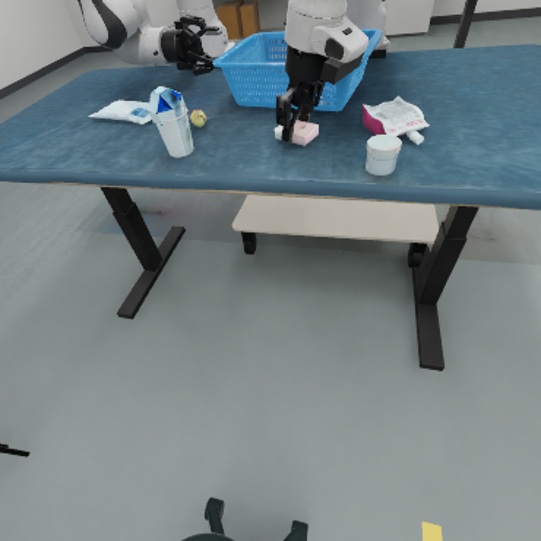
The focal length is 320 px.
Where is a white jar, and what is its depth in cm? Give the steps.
Pixel: (379, 168)
Edge pixels: (365, 162), (396, 164)
Size in the image = √((396 − 365)² + (164 − 162)²) = 31 px
Physical size ≈ 4.9 cm
Distance from the camera = focal length × physical size ÷ size in the image = 320 × 4.9 ÷ 31 = 50.6 cm
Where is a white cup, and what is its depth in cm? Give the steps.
Pixel: (176, 141)
Edge pixels: (172, 118), (188, 154)
Size in the image = √((188 − 172)² + (154 − 118)²) = 39 px
Physical size ≈ 7.9 cm
Distance from the camera = focal length × physical size ÷ size in the image = 320 × 7.9 ÷ 39 = 64.8 cm
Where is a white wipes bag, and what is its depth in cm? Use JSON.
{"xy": [138, 108], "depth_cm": 84.3}
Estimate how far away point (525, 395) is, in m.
0.971
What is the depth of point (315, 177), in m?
0.569
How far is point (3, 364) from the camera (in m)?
1.262
